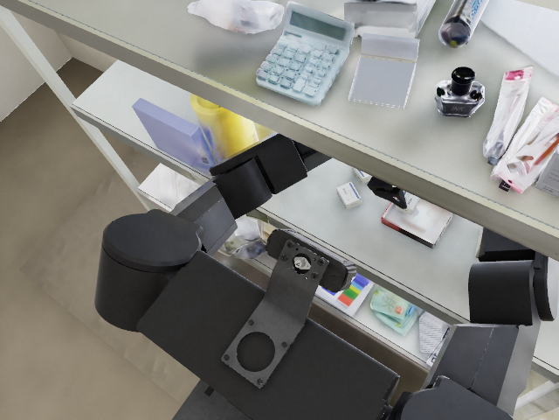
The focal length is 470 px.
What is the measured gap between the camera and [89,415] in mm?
1869

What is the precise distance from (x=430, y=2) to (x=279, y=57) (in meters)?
0.26

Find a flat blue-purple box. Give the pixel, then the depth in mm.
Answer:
(167, 124), 1112 mm

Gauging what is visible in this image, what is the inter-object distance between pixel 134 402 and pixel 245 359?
160.2 cm

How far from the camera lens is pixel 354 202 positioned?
43.24 inches

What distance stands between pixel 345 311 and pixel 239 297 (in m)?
1.02

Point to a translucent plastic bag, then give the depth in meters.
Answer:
(267, 11), 0.778 meters

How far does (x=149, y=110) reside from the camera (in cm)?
114.2

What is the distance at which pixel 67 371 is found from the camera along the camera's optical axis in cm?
197.3

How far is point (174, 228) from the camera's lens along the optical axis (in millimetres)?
620

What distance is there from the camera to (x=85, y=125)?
153.0 cm

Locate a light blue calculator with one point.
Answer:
[308,57]

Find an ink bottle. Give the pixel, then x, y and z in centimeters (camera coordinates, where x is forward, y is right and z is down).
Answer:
(477,97), at (64.1, 26.7, -15.1)

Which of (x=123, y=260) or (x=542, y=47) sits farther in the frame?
(x=542, y=47)

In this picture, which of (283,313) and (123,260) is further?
(123,260)

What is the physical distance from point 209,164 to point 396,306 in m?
0.72

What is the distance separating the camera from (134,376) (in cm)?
191.8

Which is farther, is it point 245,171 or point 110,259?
point 245,171

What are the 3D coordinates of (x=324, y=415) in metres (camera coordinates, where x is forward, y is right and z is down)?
(0.443, 0.042, 0.191)

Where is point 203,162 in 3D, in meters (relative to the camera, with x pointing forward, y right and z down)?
(1.167, -0.186, -0.117)

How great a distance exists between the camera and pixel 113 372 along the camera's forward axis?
1940 millimetres
